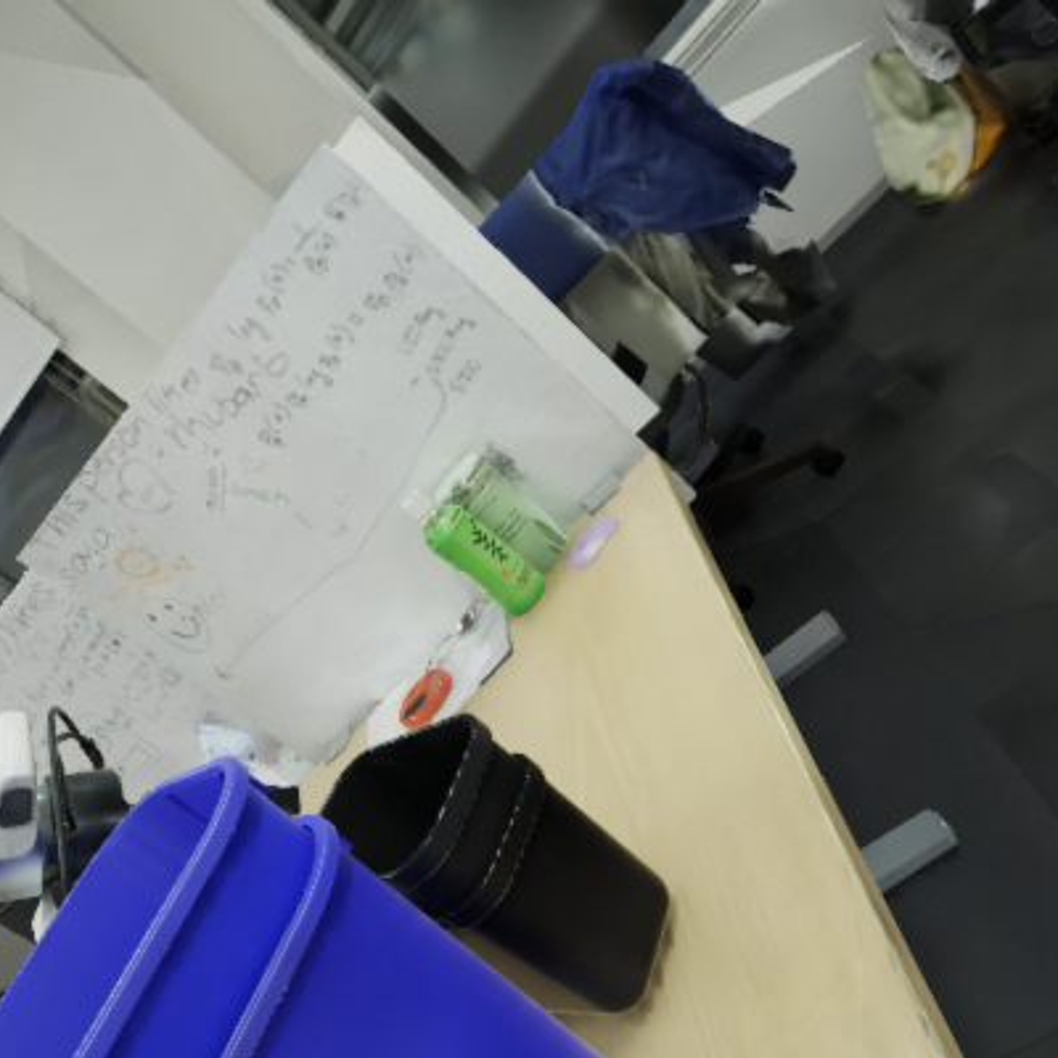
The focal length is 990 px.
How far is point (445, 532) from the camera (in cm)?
119.8
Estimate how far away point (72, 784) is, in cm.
67.6
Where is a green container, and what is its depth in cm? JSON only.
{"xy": [519, 517], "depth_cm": 125.2}
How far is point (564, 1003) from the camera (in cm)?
68.3
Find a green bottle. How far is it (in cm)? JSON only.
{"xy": [445, 522], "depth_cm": 119.9}
